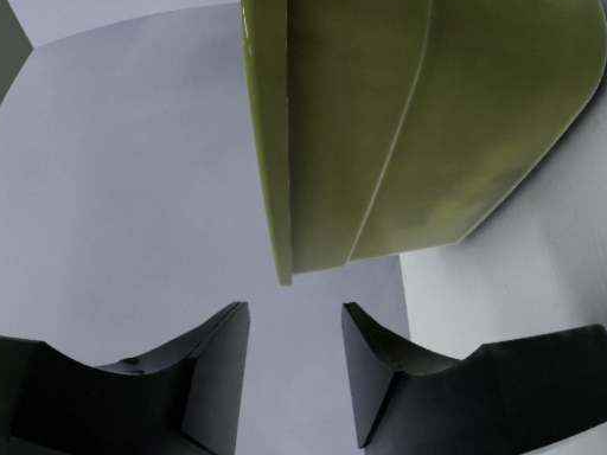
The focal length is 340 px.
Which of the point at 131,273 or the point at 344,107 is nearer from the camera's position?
the point at 344,107

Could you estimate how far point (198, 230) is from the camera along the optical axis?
1.599 ft

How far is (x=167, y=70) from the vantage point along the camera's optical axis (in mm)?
640

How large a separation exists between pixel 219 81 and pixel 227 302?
1.418 ft

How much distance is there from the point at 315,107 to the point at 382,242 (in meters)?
0.14

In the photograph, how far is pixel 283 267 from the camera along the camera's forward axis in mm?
205

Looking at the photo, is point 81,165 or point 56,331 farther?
point 81,165

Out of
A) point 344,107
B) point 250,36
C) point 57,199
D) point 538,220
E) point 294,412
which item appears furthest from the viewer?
point 57,199

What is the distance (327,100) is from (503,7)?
0.07m

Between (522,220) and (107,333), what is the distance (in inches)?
19.85

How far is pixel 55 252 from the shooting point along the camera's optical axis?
1.533 ft

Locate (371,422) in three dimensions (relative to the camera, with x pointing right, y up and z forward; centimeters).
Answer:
(1.9, -5.4, 8.3)

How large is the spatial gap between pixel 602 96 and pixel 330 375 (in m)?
0.40

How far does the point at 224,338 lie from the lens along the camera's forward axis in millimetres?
106

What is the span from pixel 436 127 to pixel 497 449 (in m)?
0.12

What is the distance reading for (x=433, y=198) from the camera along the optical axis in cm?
17.6

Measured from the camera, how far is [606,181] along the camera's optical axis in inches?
4.51

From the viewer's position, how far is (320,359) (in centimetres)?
41.6

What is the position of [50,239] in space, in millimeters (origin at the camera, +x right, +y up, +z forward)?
(-433, -15, 477)

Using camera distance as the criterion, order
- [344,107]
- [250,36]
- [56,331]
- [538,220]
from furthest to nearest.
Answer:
[56,331], [538,220], [344,107], [250,36]

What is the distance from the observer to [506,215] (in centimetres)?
20.3

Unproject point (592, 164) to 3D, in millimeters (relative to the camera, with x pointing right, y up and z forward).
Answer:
(139, 33, 123)

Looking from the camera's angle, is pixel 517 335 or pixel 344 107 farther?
pixel 517 335
